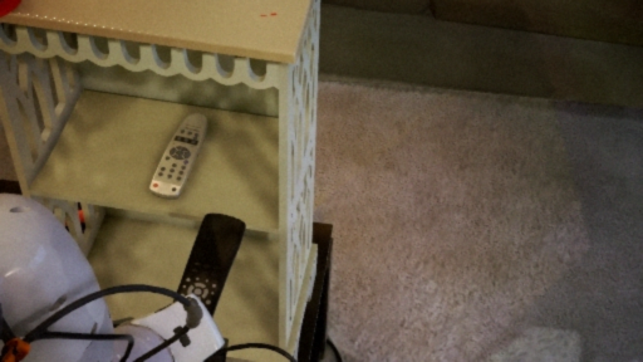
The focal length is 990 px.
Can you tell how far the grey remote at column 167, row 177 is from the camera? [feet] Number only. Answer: 4.7
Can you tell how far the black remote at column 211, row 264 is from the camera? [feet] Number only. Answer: 4.0
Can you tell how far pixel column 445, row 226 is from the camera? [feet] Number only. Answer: 8.0
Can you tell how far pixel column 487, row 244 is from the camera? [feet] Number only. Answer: 7.9
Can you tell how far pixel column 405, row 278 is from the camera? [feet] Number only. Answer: 7.6
